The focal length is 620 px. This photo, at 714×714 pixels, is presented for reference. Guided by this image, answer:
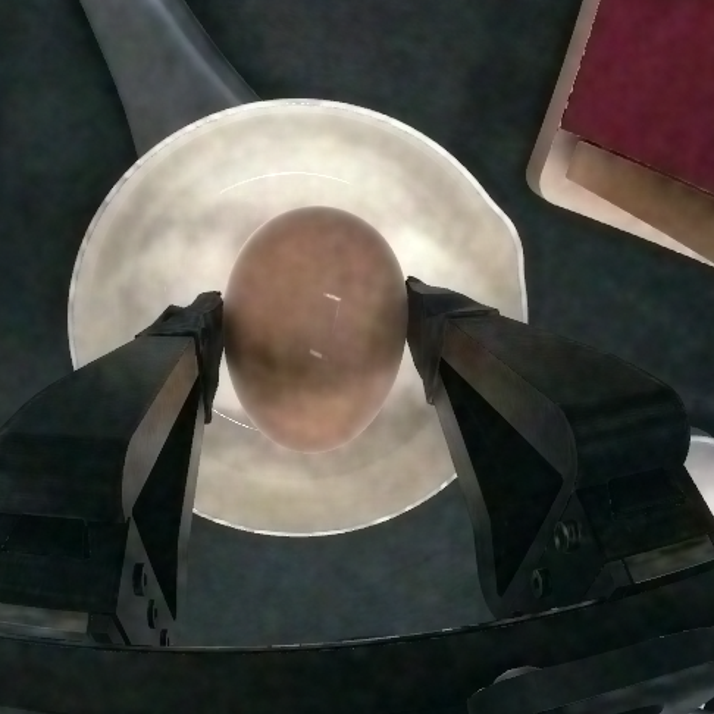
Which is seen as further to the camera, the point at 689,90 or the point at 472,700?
the point at 689,90

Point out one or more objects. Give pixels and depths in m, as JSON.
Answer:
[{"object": "egg", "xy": [345, 345], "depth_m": 0.123}]

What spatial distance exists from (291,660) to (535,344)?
2.62 inches

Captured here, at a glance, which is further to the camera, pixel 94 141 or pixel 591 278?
pixel 591 278

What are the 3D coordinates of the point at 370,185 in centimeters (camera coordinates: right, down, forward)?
(0.4, -4.7, 16.5)

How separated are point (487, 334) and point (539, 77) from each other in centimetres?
9.6

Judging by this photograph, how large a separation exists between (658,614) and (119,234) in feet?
0.478

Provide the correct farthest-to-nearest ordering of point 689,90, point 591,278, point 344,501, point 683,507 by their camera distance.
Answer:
point 591,278 → point 344,501 → point 689,90 → point 683,507

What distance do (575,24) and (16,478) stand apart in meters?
0.178

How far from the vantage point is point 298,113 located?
140 mm

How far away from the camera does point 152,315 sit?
172mm

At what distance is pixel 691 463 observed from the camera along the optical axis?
21.8cm

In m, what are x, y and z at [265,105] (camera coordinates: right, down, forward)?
(-0.020, -0.056, 0.128)

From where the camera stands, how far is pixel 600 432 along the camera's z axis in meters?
0.079

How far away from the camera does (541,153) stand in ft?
0.550

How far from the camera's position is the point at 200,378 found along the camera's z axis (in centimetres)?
12.3

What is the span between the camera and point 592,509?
0.254 feet

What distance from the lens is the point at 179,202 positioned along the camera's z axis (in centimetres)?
15.9
